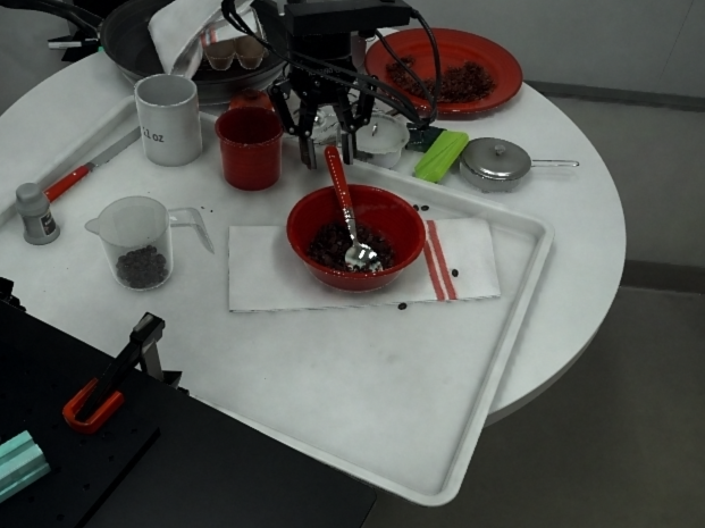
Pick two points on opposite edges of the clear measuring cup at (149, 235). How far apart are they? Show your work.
Real size ≈ 11.5 cm
Edge pixels: (107, 259), (196, 209)
Size in pixels = sqrt((196 - 107)^2 + (259 - 209)^2) = 102 px
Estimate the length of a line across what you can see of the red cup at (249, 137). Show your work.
Real size ≈ 11.4 cm
Edge pixels: (244, 106), (259, 190)
Size in pixels = sqrt((259 - 244)^2 + (190 - 106)^2) = 85 px
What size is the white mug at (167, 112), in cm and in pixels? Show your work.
Real size ≈ 12.4 cm
Edge pixels: (164, 74), (172, 166)
Size in pixels = sqrt((172 - 164)^2 + (166 - 74)^2) = 92 px
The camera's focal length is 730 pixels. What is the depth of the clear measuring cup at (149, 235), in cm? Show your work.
Distance from the camera = focal length * real size / size in pixels = 730 * 11.5 / 102 = 82.3 cm
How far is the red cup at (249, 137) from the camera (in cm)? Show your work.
Distance from the camera = focal length * real size / size in pixels = 730 * 11.4 / 85 = 97.9 cm
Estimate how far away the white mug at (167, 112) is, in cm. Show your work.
Distance from the camera = focal length * real size / size in pixels = 730 * 12.4 / 92 = 98.4 cm
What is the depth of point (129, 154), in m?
1.02
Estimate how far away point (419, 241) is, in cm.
85.0
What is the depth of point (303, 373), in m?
0.79
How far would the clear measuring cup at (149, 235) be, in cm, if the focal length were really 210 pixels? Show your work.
Distance from the camera = focal length * real size / size in pixels = 210 * 11.5 / 102 = 23.7 cm
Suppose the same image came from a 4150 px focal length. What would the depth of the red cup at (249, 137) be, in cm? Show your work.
Distance from the camera = focal length * real size / size in pixels = 4150 * 11.4 / 85 = 556.6 cm
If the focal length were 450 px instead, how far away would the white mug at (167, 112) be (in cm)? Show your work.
Distance from the camera = focal length * real size / size in pixels = 450 * 12.4 / 92 = 60.7 cm
